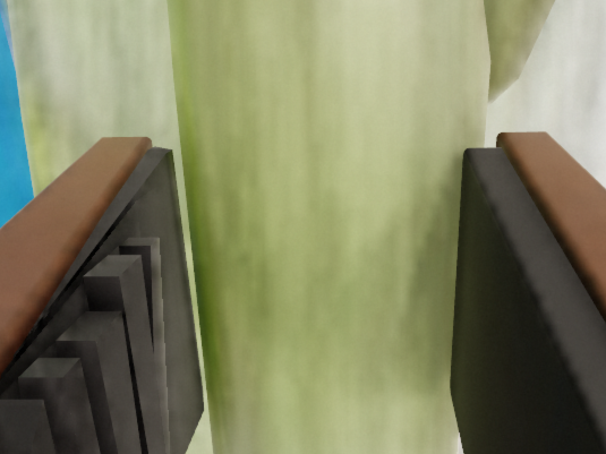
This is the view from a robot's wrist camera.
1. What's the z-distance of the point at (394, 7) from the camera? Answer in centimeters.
5.0 centimeters
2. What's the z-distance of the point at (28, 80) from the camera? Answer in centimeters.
9.9 centimeters
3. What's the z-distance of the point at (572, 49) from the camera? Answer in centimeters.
8.9 centimeters
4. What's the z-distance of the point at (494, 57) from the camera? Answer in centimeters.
6.0 centimeters
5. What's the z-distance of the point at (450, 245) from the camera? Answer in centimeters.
6.3 centimeters
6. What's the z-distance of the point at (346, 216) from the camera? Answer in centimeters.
5.6 centimeters
